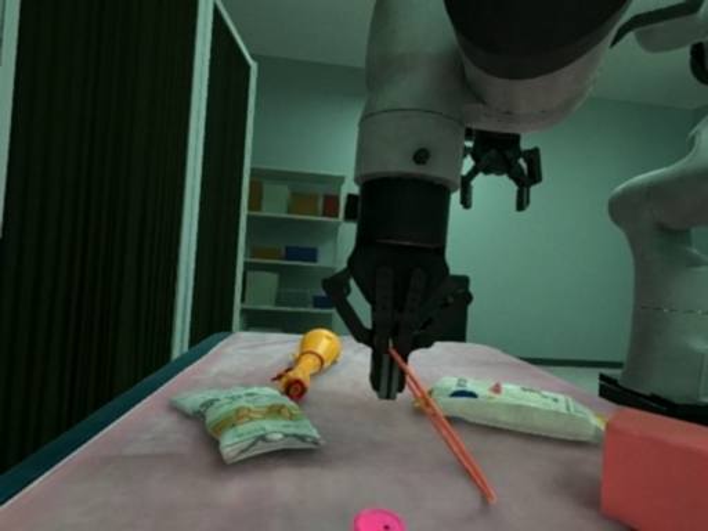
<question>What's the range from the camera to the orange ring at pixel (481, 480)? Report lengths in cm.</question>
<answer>about 26.0 cm</answer>
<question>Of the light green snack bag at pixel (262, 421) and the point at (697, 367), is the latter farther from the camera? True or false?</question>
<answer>true</answer>
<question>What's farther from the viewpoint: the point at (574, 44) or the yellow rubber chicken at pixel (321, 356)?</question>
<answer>the yellow rubber chicken at pixel (321, 356)</answer>
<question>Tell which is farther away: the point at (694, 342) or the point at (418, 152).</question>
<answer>the point at (694, 342)</answer>
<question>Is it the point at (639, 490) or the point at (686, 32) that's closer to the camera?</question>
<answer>the point at (639, 490)</answer>
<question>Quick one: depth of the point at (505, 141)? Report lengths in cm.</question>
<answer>about 63.7 cm</answer>
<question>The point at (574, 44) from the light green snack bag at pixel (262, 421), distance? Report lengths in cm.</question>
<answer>about 37.1 cm</answer>
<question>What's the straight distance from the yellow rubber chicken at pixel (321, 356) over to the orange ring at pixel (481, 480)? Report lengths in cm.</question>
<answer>about 41.7 cm</answer>
